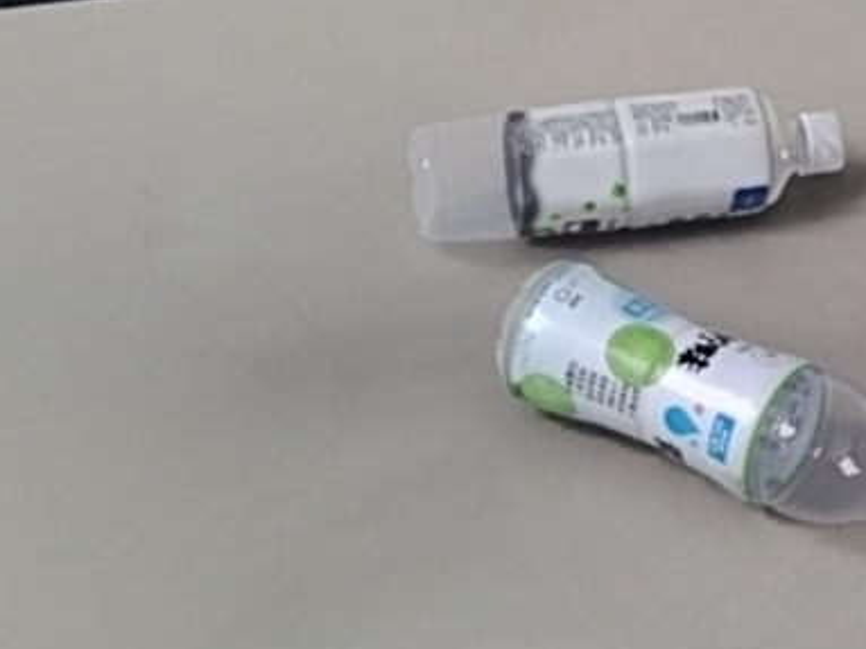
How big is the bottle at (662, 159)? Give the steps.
Real size ≈ 20.2 cm
Edge pixels: (413, 184), (813, 144)
Apparent size = √((813 - 413)² + (184 - 144)²) = 402 px
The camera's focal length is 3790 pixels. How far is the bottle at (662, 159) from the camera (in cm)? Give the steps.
Depth = focal length · real size / apparent size = 3790 · 20.2 / 402 = 190.4 cm
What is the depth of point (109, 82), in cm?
196.8
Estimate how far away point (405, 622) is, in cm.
166.8
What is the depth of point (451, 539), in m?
1.711
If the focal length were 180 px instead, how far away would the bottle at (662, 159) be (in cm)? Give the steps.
Depth = focal length · real size / apparent size = 180 · 20.2 / 402 = 9.0 cm
